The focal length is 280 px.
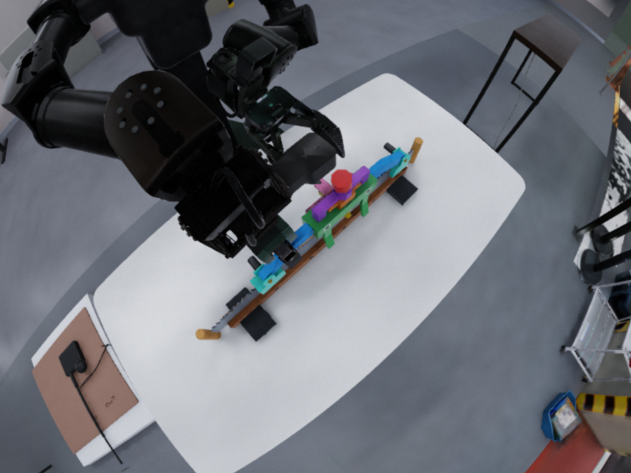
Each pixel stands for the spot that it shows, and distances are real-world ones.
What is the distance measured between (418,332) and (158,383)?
1180 mm

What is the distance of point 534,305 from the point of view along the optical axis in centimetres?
128.7

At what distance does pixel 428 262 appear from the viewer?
60.4 cm

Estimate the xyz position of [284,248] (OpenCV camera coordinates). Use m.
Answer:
(-0.041, 0.015, 0.360)

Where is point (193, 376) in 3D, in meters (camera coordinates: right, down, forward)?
(-0.276, 0.316, 0.534)

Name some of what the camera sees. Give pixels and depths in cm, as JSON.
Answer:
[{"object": "rack", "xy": [583, 341], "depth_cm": 109.7}, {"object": "container", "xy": [558, 435], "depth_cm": 89.0}, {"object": "teal-green block", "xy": [257, 281], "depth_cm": 51.7}, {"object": "flat brown board", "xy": [109, 404], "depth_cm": 106.2}, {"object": "purple bracket", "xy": [318, 208], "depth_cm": 46.7}]

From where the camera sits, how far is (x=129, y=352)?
1.812 feet

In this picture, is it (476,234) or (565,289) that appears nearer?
(476,234)

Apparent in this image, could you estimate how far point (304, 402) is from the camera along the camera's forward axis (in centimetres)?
51.2

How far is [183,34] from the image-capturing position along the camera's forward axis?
51.8cm

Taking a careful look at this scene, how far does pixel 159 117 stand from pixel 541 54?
1.695 metres

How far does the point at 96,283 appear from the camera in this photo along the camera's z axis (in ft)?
4.633

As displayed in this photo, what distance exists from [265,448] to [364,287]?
1.387 ft

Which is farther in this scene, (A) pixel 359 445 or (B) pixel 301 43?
(A) pixel 359 445

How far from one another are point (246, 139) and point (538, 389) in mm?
2203

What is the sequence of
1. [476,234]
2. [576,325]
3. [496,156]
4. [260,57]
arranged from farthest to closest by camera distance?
[576,325] → [496,156] → [476,234] → [260,57]

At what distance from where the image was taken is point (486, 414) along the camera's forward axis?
3.611 ft

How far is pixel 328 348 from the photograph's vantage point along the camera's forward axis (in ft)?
1.806
